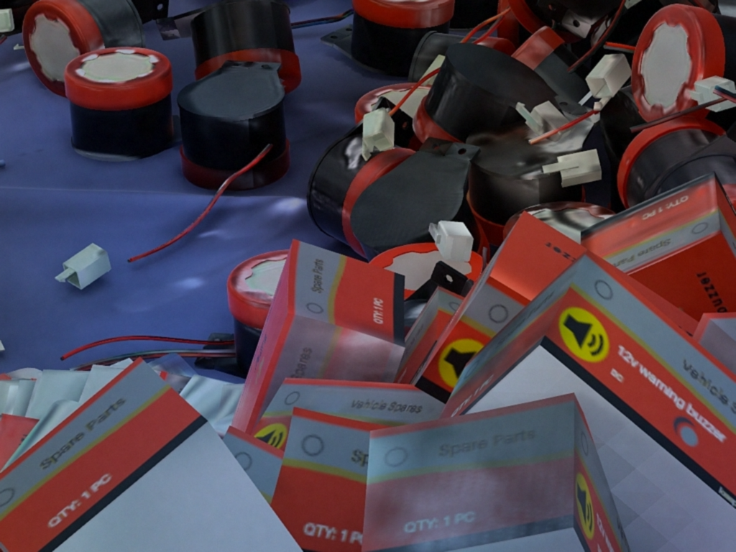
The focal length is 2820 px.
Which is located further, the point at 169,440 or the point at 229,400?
the point at 229,400

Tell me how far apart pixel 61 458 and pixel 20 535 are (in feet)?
0.081

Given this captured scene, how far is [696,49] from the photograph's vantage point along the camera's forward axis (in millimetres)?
1153

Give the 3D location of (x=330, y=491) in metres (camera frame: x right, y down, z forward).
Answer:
(-0.010, 0.058, 0.767)

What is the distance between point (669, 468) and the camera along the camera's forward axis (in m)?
0.692

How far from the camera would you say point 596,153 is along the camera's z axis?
3.946ft

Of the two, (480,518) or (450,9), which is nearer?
(480,518)

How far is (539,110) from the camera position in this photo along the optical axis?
1.223 meters

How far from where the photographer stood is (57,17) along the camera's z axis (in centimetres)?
141.0

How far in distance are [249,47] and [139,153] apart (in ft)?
0.245

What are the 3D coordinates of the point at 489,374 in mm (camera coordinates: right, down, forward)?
(31, 25, 712)

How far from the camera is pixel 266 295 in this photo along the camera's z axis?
1.145 meters

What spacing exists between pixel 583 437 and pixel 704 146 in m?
0.458

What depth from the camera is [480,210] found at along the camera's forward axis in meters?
1.224

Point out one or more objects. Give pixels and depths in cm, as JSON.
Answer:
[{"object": "buzzer", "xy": [136, 111], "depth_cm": 134.9}]

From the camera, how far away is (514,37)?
142.0 centimetres

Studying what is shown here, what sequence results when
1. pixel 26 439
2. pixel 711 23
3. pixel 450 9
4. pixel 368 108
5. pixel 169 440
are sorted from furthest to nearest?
pixel 450 9 → pixel 368 108 → pixel 711 23 → pixel 26 439 → pixel 169 440

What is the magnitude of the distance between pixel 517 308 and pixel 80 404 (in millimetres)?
296
